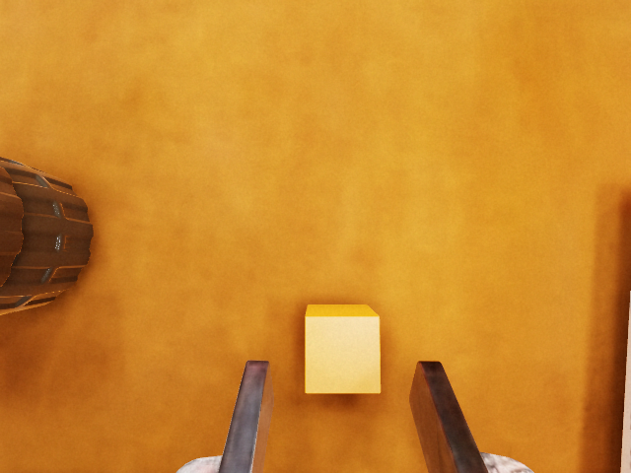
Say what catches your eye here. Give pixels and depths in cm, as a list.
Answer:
- small yellow block (330, 332): 10.0 cm

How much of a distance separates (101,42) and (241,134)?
7.7 cm

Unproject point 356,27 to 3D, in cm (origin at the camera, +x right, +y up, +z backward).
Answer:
(1.8, 9.5, -13.5)

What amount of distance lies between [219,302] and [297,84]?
0.10m

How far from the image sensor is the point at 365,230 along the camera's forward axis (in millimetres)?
128

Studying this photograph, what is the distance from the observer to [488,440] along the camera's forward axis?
0.12 meters

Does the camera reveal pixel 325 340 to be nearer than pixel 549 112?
Yes

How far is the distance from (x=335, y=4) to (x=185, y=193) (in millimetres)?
109

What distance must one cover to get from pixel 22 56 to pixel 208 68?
0.281ft

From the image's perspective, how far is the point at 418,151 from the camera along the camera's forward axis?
0.429ft

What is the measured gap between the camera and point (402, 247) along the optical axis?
0.419 ft

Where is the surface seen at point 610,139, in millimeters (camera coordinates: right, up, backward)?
(133, 44, -134)

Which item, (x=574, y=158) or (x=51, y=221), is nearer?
(x=51, y=221)

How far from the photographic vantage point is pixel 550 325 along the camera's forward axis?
0.13 metres

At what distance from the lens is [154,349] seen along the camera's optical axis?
0.411 feet

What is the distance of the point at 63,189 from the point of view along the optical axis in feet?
0.40

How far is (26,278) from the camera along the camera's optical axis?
0.340 ft

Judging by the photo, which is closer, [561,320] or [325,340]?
[325,340]
